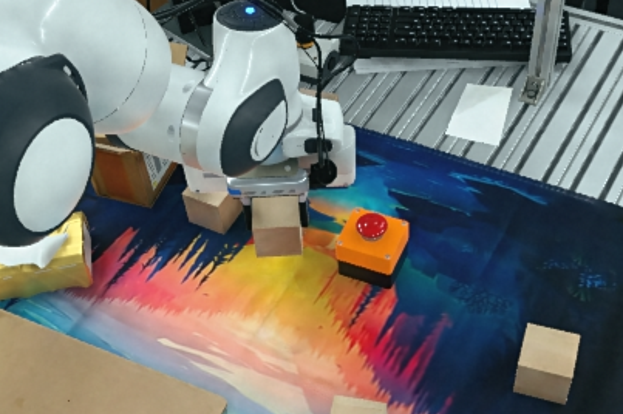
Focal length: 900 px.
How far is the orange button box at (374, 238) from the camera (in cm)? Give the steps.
True span ≈ 9.4 cm
Edge pixels: (362, 281), (381, 214)
Apparent span = √((381 − 362)² + (281 − 214)²) = 70 px
Depth = focal length × true span / apparent span = 900 × 9.4 / 70 = 120.9 cm
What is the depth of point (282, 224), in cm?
110.4
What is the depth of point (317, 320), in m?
1.14
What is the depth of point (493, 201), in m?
1.23
